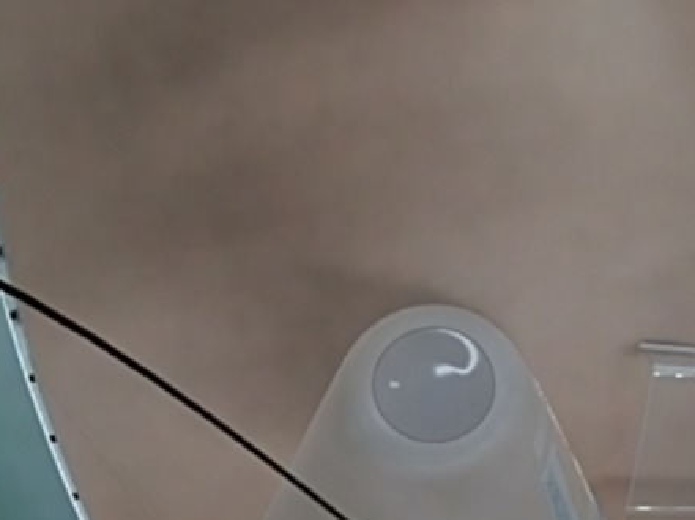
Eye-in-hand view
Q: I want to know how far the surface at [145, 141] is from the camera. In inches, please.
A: 12.1
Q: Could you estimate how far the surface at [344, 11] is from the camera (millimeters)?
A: 285
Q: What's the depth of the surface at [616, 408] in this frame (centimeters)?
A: 28.6
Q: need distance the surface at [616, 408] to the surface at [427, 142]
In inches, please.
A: 6.5
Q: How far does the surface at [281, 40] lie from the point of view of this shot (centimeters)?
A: 29.2
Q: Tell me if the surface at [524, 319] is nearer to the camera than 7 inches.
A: No
